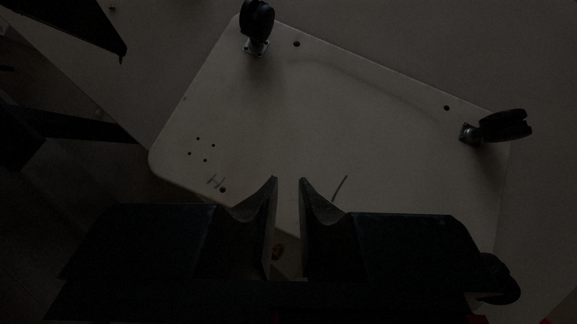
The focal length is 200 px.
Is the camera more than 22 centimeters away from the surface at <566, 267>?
Yes.
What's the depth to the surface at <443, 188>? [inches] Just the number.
11.1
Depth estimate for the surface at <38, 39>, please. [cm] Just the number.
35.8
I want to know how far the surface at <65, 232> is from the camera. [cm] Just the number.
47.3
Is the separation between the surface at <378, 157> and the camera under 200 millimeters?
No.
